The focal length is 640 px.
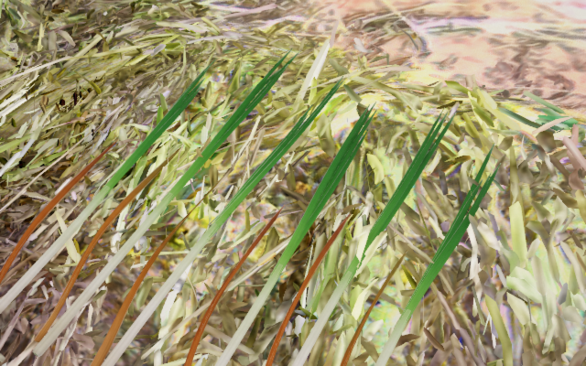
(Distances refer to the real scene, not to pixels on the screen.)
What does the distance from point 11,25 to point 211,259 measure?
61.9cm

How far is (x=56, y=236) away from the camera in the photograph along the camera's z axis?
2.193 feet

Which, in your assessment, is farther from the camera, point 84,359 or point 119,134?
point 119,134

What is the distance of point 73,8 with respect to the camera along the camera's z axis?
110.0cm

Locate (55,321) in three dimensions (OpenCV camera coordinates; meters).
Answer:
(-0.231, 0.135, 0.624)

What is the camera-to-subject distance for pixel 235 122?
29.45 inches

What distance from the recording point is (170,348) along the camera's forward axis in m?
0.649

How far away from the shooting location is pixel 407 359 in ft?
1.903

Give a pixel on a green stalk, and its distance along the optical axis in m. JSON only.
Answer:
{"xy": [271, 160], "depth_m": 0.709}

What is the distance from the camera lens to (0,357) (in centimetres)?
60.5

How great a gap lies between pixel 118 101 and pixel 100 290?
314 mm

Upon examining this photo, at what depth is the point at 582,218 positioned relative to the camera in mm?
635

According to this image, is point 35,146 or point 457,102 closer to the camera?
point 35,146

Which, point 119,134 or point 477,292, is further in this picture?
point 119,134

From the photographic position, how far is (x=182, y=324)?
650 millimetres

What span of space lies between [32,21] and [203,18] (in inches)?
11.37

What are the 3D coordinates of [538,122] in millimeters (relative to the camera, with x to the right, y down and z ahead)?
(329, -81, 859)

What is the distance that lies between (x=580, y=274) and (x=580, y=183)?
10.5 cm
